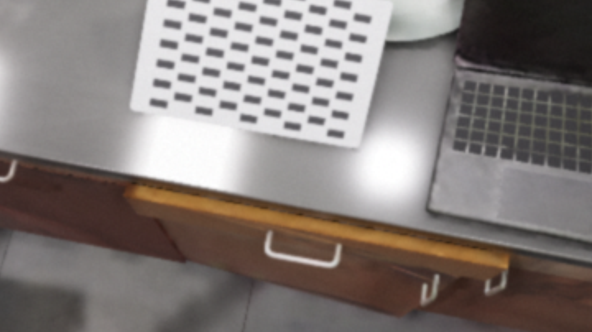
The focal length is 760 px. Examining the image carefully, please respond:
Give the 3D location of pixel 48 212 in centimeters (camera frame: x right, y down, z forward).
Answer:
(-48.0, 9.1, 147.2)

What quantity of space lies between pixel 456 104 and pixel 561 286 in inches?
16.05

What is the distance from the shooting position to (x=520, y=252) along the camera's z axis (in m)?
0.970

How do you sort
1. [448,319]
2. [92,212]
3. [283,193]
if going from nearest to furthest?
[283,193] < [92,212] < [448,319]

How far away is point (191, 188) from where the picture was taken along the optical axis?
97.4 cm

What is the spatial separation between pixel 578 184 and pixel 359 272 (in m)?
0.468

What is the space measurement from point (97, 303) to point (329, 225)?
1.004 metres

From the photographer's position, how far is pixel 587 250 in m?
0.952

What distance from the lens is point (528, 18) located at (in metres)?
0.970

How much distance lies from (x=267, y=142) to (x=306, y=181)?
0.073 m

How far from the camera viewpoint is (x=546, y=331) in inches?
66.32

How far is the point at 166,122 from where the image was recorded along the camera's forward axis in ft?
3.251

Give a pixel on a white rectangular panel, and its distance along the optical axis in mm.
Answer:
(283, 36), 981 mm

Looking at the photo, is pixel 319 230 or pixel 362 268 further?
pixel 362 268

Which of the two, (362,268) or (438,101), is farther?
(362,268)

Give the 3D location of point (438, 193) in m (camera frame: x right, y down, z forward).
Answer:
(0.176, 0.033, 0.954)

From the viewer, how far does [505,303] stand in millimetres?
1450

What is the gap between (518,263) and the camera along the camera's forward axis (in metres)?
1.069
